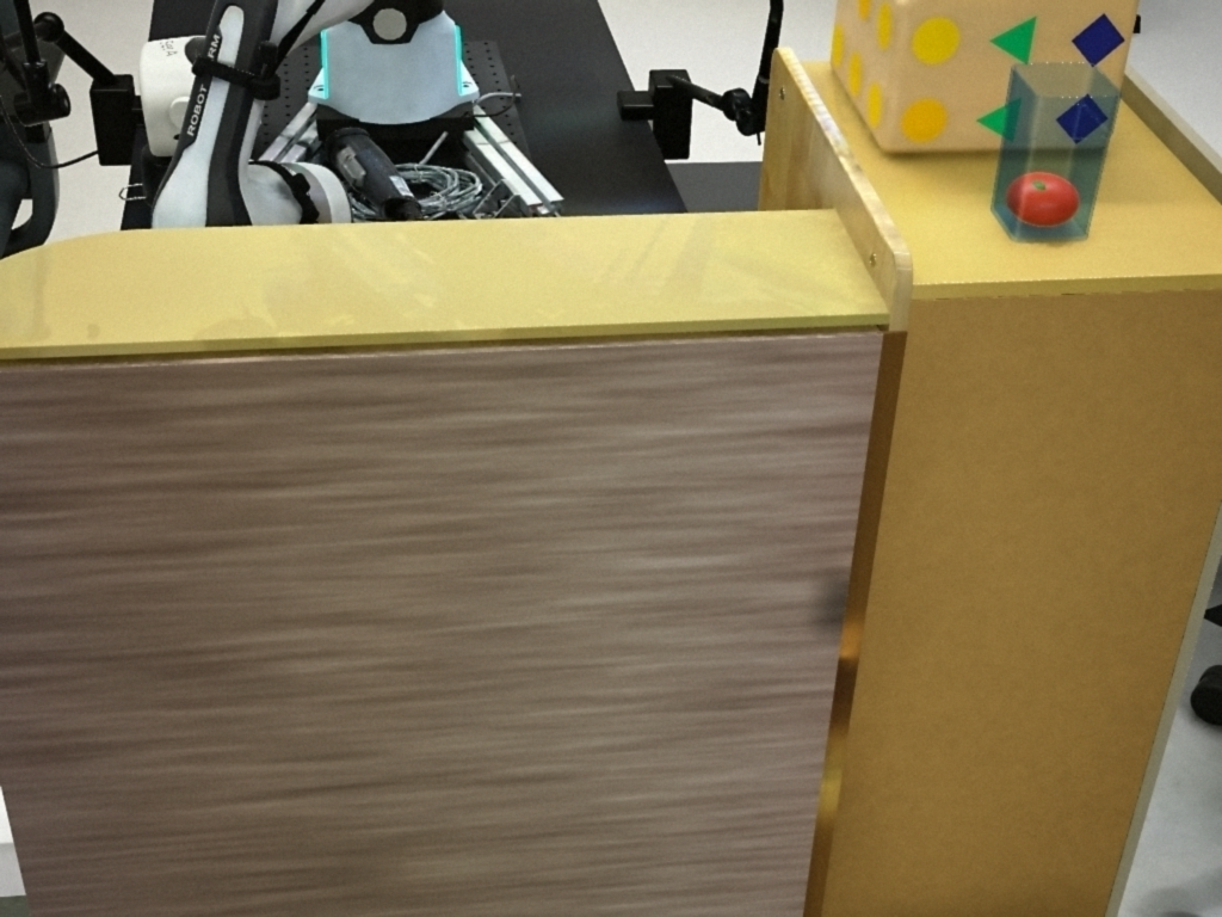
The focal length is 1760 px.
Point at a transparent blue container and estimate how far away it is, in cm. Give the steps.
Location: (1056, 191)
Endpoints: (1043, 242), (1068, 62)
Apparent span = sqrt((1068 - 1043)^2 + (242 - 62)^2) = 182 px
True span: about 12.2 cm
Distance = focal length * true span / apparent span = 1760 * 12.2 / 182 = 118.0 cm
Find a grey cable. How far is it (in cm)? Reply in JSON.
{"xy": [440, 201], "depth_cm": 182.1}
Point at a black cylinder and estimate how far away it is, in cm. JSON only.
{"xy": [386, 190], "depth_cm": 179.2}
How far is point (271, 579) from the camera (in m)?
1.198
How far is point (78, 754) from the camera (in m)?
1.262
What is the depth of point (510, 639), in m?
1.257
